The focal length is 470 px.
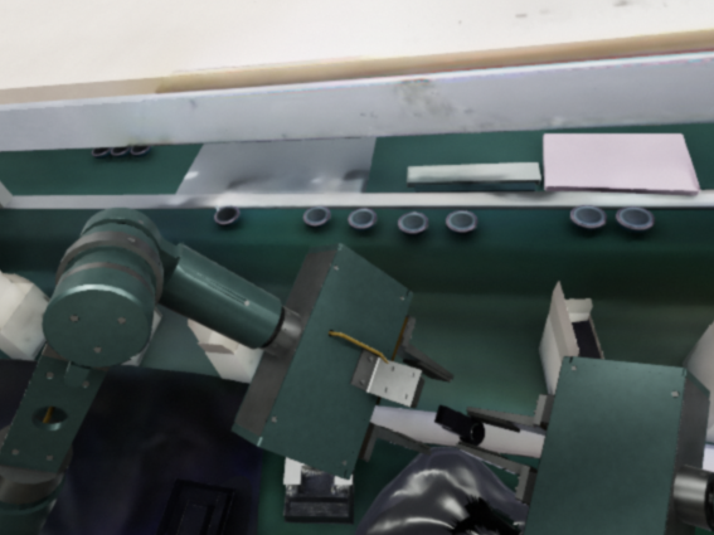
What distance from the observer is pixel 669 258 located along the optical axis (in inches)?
30.70

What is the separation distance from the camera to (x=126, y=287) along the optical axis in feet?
0.67

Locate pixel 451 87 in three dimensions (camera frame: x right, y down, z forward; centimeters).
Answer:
(6.0, -11.7, 31.2)

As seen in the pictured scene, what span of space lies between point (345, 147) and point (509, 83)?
2.594 feet

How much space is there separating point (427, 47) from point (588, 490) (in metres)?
0.32

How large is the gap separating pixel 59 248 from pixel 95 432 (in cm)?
54.2

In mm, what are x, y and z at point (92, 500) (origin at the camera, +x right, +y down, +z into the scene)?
(-319, 280, 549)

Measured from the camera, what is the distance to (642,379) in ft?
1.16

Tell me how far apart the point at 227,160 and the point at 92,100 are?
0.76 meters

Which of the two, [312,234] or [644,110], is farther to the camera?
[312,234]

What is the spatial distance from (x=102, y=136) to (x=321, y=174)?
0.66m

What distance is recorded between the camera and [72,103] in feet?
1.19

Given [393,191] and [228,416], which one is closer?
[228,416]

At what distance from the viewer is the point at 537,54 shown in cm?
29.5

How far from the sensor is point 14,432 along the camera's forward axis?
251mm

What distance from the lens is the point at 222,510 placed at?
584 millimetres

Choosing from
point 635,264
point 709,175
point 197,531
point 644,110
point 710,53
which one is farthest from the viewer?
point 709,175

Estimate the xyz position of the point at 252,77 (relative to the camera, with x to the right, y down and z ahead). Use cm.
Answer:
(-7.6, -13.7, 33.1)

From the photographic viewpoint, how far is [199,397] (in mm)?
698

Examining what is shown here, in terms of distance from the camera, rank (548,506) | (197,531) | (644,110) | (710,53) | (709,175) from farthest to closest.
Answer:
1. (709,175)
2. (197,531)
3. (548,506)
4. (644,110)
5. (710,53)

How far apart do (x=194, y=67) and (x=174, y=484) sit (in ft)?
1.70

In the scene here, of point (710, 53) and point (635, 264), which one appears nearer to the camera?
point (710, 53)

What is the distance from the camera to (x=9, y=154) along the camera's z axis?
1275 millimetres
